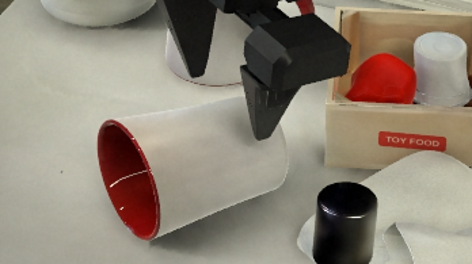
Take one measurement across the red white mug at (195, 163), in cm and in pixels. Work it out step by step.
Physical size ≈ 7.9 cm
Endpoints: (173, 109), (215, 212)
Size in the image = √((215 - 173)² + (212 - 109)²) = 111 px
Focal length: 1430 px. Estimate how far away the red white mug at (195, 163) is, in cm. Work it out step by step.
Distance from the camera = focal length × physical size / size in the image = 1430 × 7.9 / 111 = 101.8 cm
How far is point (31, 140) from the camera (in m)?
1.11
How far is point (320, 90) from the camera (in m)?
1.18
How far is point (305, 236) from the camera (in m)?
1.02
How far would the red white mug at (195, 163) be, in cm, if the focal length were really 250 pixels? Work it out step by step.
Distance from the camera = focal length × physical size / size in the image = 250 × 7.9 / 111 = 17.8 cm
